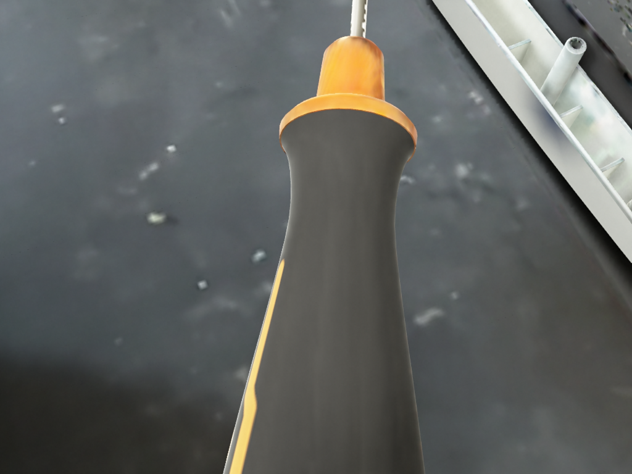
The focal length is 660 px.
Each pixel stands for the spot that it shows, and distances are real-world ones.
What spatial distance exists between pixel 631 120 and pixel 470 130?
0.060 meters

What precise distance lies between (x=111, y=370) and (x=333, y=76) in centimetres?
14.4

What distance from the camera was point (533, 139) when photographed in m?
0.258

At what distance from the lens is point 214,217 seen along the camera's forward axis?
241 millimetres

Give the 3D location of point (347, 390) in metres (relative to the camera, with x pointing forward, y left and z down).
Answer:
(0.091, -0.004, 0.021)

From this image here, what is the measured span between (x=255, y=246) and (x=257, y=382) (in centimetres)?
14.3

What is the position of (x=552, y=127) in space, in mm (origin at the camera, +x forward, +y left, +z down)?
(233, -84, -39)

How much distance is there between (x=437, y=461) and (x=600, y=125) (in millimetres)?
128

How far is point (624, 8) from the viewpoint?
0.200 meters

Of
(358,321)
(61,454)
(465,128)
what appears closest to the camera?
(358,321)

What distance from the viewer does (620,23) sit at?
8.00 inches

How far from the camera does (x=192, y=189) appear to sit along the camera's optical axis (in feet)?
0.803

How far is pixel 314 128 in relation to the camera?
112 mm

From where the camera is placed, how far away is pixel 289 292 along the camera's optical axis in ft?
0.333

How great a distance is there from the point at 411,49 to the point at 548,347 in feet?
0.425

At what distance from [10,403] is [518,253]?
183 mm

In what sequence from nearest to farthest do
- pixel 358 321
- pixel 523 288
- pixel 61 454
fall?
pixel 358 321 < pixel 61 454 < pixel 523 288

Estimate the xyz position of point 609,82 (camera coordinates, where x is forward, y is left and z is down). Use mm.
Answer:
(218, -97, -51)

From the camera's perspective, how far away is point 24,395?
0.712 feet

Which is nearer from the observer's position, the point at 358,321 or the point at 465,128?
the point at 358,321

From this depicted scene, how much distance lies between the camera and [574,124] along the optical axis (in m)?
0.242

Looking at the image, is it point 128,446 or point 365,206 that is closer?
point 365,206
